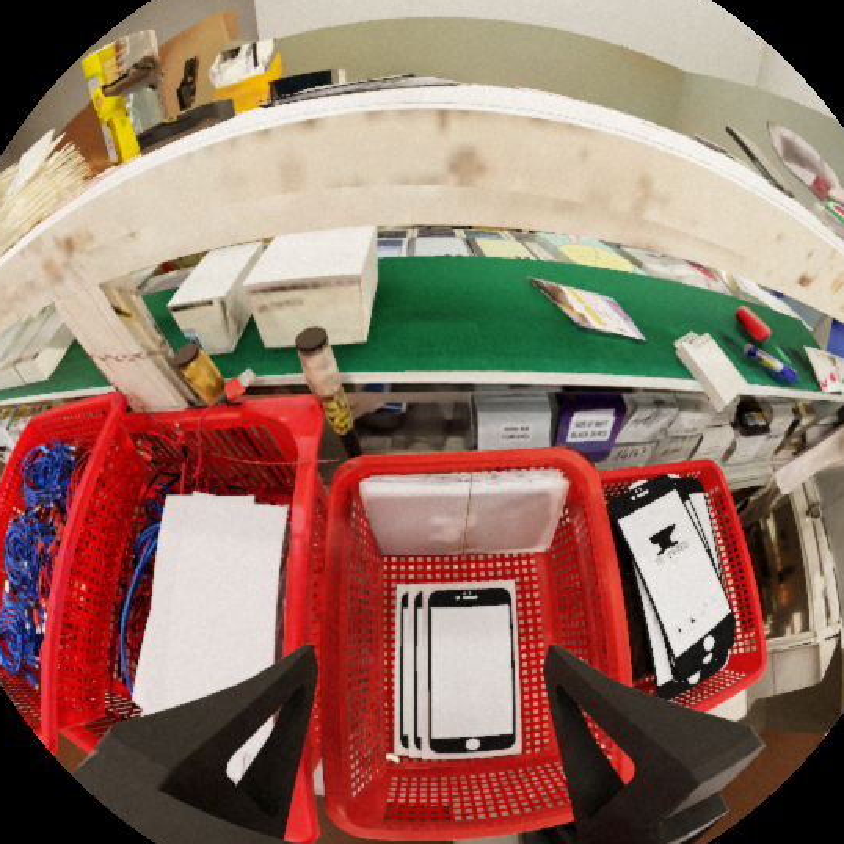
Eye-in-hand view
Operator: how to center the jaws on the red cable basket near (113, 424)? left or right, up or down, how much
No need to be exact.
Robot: 9 inches to the left; 3 inches up
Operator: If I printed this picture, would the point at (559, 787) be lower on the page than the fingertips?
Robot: Yes
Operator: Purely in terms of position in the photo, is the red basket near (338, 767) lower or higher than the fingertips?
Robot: Lower
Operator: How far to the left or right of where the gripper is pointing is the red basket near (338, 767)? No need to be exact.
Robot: 2 inches to the left
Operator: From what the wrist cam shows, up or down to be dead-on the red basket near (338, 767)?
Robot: Down
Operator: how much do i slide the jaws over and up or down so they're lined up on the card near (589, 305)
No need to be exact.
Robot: 6 inches to the right; 6 inches up
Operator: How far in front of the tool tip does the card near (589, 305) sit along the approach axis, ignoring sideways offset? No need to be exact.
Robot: ~9 inches
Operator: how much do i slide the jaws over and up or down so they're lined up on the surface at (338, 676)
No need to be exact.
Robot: 2 inches to the left; 4 inches down
